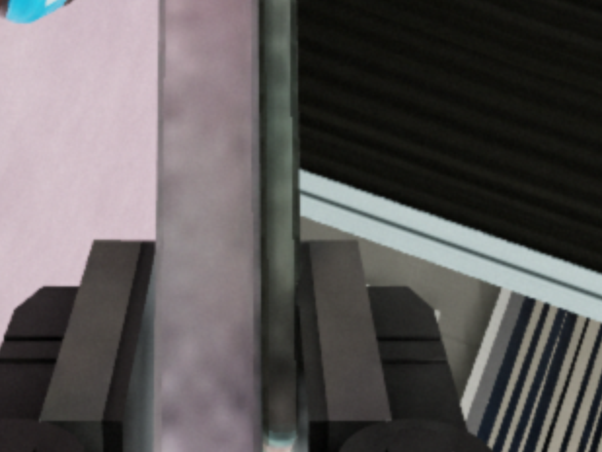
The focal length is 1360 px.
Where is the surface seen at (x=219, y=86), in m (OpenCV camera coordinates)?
(-0.008, -0.013, 0.131)

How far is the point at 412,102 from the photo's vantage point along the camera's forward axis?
4.212 feet

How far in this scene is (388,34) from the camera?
126.5 centimetres

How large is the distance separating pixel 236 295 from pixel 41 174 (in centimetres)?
52.6

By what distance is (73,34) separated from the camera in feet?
2.017

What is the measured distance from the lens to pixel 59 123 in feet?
2.090

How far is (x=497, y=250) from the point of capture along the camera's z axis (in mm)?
1305

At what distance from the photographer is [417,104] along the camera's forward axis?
1.283 m

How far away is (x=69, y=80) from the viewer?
630 mm

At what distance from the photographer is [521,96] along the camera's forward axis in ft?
4.099

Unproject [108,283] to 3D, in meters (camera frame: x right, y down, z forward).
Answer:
(-0.018, 0.005, 0.130)

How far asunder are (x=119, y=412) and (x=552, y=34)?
45.23 inches

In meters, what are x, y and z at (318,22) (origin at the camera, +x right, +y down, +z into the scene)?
(0.017, -0.192, 1.281)

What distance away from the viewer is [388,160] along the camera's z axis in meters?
1.314

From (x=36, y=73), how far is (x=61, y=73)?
2.8 cm

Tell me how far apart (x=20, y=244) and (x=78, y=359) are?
21.17 inches
